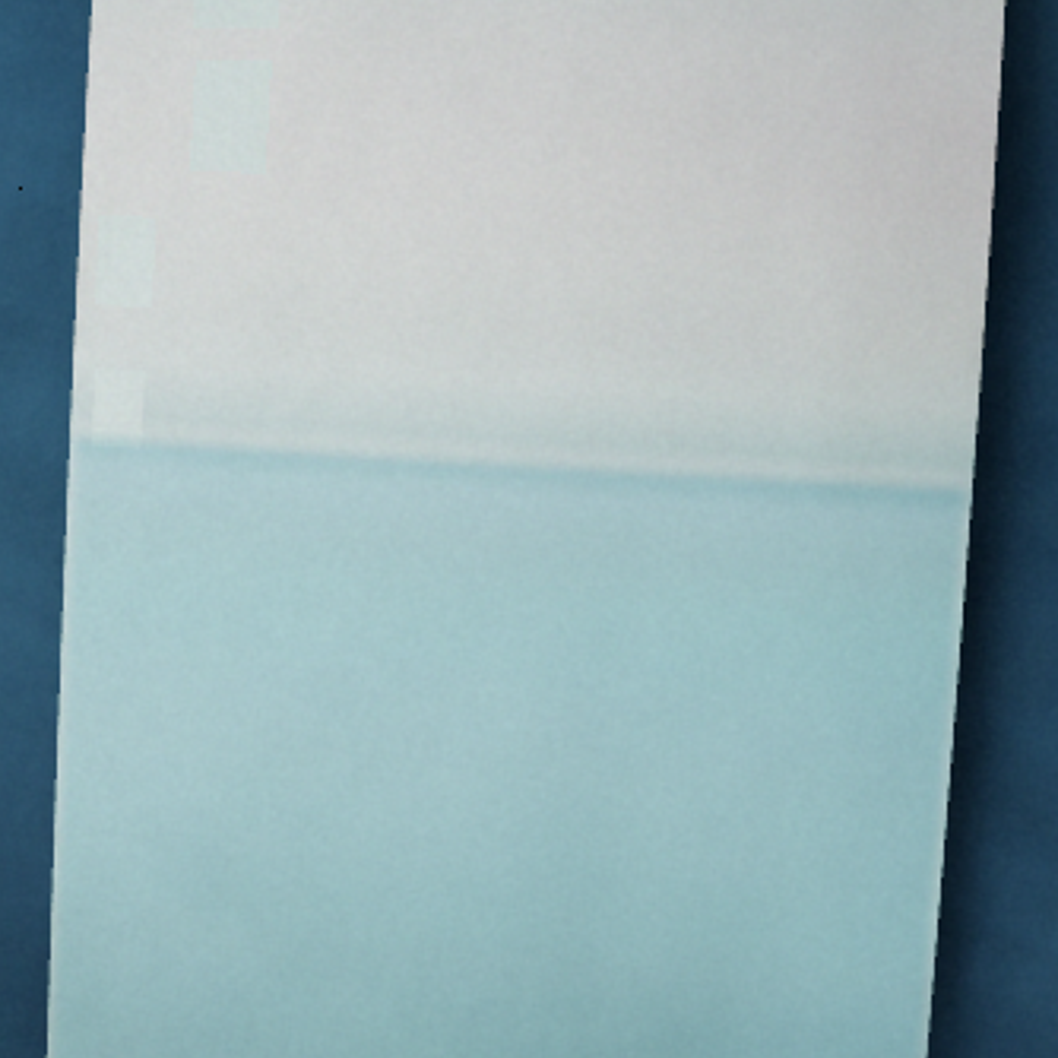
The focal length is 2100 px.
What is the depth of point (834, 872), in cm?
15.8
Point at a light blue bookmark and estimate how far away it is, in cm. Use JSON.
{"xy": [704, 261], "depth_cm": 15.1}
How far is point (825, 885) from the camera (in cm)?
15.8
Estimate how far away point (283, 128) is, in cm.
15.7
